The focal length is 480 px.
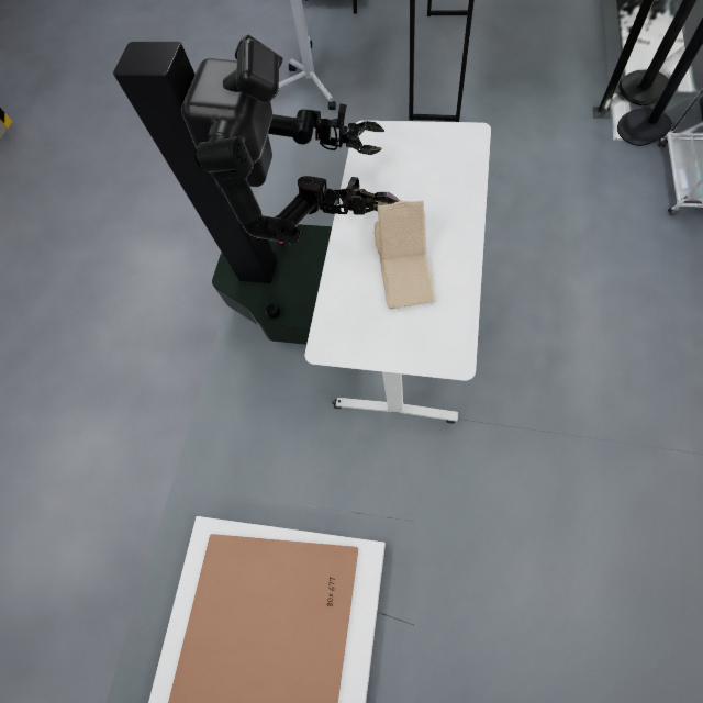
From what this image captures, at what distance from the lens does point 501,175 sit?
9.700 feet

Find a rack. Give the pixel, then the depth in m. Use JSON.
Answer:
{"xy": [691, 191], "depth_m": 2.545}

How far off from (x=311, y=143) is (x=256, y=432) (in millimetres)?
1997

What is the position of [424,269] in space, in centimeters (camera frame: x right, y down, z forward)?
(27.1, -30.4, 177.4)

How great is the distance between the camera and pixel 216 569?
208.9 cm

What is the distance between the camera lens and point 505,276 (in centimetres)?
266.2

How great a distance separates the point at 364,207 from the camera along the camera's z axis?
5.783 ft

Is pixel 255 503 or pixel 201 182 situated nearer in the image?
pixel 201 182

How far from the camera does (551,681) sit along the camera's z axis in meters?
1.892

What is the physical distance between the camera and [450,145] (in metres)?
2.038

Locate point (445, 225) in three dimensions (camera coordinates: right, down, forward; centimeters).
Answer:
(36.8, -49.3, 187.4)

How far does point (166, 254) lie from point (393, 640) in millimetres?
2448

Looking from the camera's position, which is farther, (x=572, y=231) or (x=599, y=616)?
(x=572, y=231)

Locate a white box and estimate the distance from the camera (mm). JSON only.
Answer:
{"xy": [359, 648], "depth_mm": 1921}

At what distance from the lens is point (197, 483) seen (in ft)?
7.739

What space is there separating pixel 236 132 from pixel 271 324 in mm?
1026

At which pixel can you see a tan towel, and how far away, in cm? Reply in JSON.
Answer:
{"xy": [395, 249], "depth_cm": 178.3}

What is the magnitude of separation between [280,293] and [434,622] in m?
1.631

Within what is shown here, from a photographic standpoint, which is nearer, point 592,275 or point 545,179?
point 592,275

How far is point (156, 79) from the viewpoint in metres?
1.401
